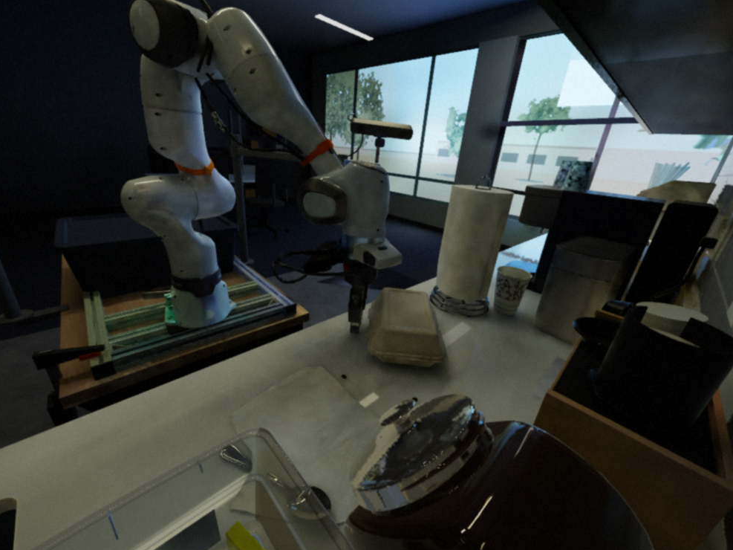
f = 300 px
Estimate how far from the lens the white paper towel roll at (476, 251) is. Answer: 730 millimetres.
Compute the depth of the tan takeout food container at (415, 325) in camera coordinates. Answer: 589 millimetres.
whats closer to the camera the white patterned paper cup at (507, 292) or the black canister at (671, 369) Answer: The black canister.
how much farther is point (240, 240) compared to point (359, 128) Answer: 475 millimetres.
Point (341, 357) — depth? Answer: 597 millimetres.
